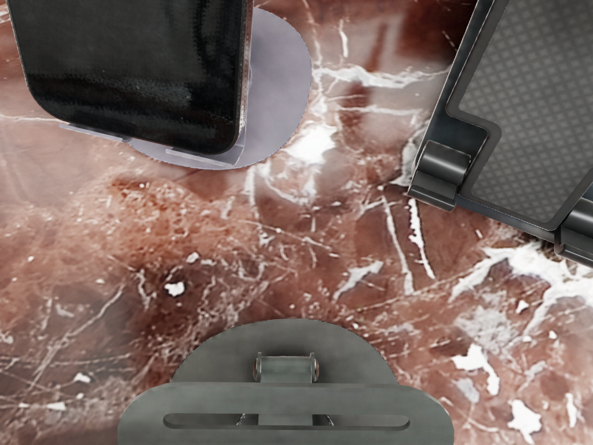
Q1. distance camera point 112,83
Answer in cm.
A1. roughly 15.8 cm

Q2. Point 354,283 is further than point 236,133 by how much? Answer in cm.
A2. roughly 2.7 cm

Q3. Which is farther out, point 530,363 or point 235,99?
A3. point 530,363

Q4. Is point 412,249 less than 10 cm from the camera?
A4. no

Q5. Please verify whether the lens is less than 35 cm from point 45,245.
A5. yes

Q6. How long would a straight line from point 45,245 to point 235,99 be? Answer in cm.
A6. roughly 9.5 cm

